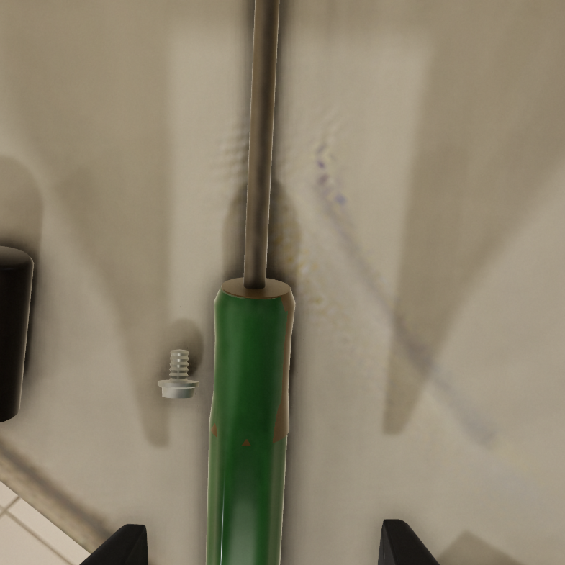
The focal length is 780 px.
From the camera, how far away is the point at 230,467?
0.108 meters

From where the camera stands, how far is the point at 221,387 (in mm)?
107

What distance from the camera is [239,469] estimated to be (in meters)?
0.109

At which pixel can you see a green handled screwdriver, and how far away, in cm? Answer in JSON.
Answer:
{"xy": [250, 331], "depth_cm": 10.3}

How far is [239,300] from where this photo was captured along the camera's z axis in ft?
0.335

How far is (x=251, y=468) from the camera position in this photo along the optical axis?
0.108 m

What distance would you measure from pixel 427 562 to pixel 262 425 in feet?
0.094

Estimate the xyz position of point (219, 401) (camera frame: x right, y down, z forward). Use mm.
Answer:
(-9, 16, 108)

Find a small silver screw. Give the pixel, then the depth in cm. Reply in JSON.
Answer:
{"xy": [170, 390], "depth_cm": 11.2}

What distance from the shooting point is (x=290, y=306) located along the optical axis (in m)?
0.105

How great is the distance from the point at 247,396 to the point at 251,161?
31 mm

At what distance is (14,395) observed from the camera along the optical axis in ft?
0.366

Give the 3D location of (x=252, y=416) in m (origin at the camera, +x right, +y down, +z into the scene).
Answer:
(-0.004, 0.018, 0.106)

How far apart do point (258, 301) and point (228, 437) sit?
2.0 cm

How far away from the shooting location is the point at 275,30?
9.6cm
